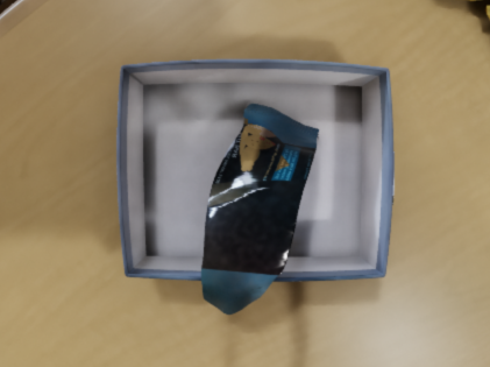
<question>How far away from the viewer does the wrapped snack bar @ x=248, y=184 sit?</question>
<answer>255 mm</answer>
<question>Need to know how long the wrapped snack bar @ x=248, y=184 is before moving on.</question>
<answer>136 mm</answer>
